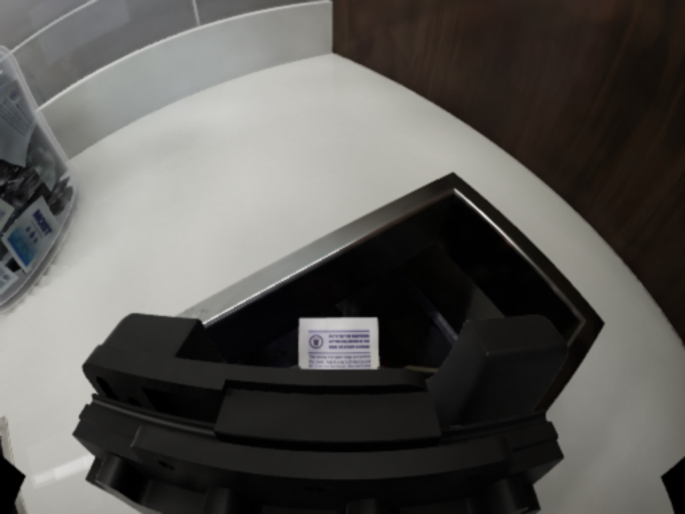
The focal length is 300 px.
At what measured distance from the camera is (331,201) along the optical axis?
233mm

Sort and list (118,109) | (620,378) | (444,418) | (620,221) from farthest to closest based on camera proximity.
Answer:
(118,109), (620,221), (620,378), (444,418)

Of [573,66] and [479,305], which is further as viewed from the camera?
[479,305]

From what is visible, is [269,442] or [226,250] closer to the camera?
[269,442]

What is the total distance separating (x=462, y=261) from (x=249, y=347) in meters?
0.21

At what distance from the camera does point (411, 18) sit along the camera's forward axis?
275 mm

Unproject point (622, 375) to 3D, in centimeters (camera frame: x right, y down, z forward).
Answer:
(21.1, 8.9, 14.3)

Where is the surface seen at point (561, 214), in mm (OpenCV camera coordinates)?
(207, -40, 230)

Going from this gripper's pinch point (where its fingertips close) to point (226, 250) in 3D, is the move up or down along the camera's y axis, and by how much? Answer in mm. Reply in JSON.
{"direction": "up", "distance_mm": 67}

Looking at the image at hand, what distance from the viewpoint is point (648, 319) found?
0.17 meters

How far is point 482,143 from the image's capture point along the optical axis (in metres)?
0.29

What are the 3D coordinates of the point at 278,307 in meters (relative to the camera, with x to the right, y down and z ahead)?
(-0.046, 0.036, 0.210)

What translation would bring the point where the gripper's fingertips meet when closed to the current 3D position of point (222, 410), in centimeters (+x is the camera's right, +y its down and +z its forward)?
(-1.3, -4.2, -12.0)

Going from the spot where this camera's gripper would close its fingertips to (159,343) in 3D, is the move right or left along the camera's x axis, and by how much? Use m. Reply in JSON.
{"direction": "left", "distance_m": 0.029}

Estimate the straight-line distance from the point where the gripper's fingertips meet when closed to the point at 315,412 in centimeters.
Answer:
12.7

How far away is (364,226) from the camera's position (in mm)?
217

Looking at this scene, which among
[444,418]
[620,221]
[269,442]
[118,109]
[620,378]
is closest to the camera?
[269,442]

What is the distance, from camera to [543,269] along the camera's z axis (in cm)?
19.5

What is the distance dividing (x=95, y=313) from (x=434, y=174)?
307 millimetres

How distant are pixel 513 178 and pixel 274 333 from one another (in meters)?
0.26

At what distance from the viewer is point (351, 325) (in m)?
0.16

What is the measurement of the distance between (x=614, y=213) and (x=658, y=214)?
0.152 ft

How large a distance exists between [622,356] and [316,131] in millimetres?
349

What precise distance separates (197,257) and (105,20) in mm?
371

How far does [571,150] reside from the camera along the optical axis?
0.677 ft

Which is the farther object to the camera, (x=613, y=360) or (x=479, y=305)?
(x=479, y=305)

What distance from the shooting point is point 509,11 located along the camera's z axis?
0.584ft
